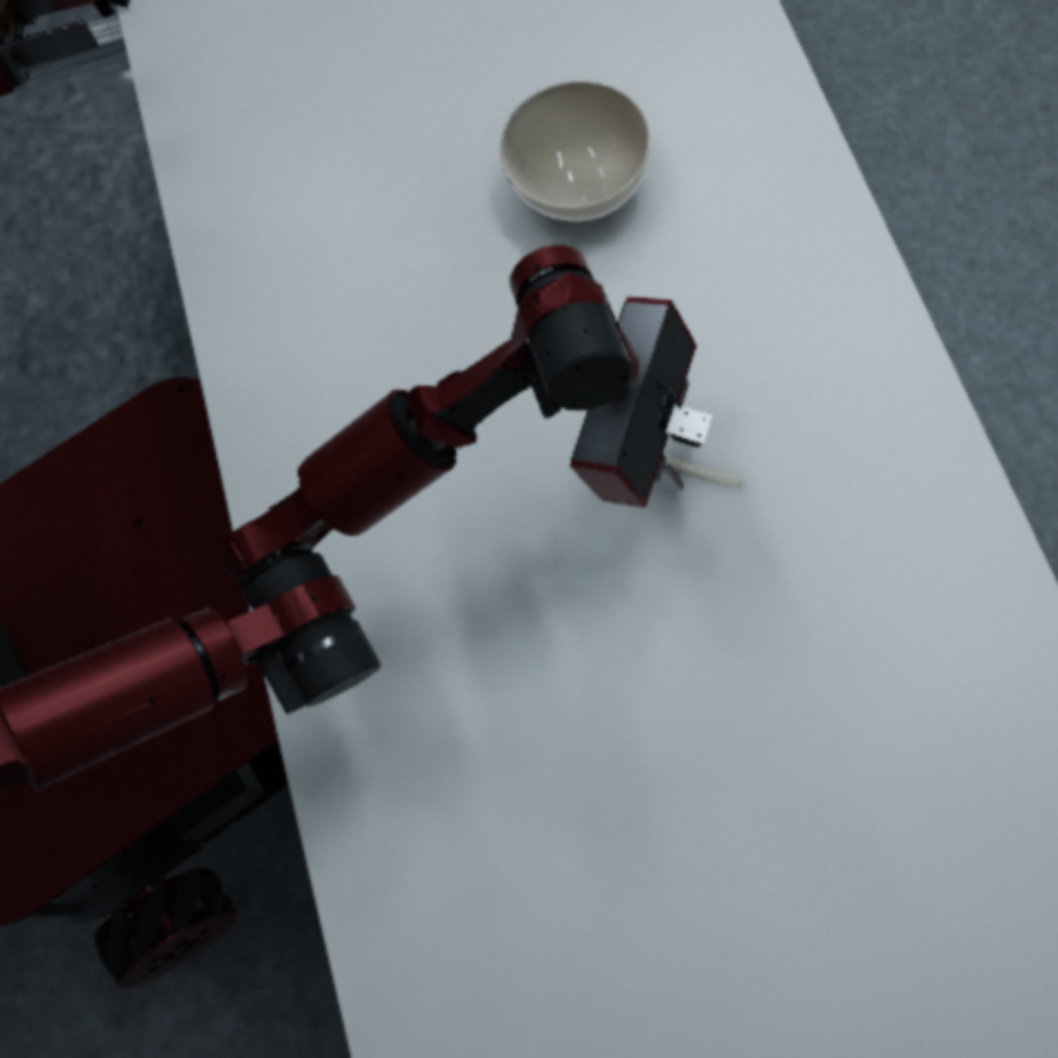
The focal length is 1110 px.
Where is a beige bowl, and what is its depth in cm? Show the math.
Pixel: (576, 162)
Edge pixels: (500, 149), (650, 149)
Apparent size = 650 - 500 = 150 px
Real size ≈ 15.1 cm
Distance from the camera = focal length · real size / apparent size = 1110 · 15.1 / 150 = 111.7 cm
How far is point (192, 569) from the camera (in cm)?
147.0
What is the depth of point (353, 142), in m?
1.204
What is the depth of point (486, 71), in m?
1.220
